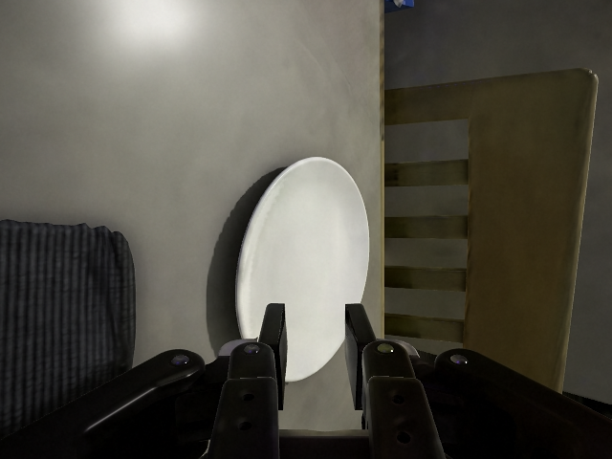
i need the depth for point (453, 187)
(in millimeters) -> About 1137 mm
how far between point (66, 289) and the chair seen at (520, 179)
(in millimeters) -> About 380 mm
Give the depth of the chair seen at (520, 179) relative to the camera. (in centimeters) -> About 39 cm
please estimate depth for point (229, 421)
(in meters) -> About 0.08 m
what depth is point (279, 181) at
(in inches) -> About 9 in
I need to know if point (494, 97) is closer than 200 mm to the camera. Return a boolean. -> False
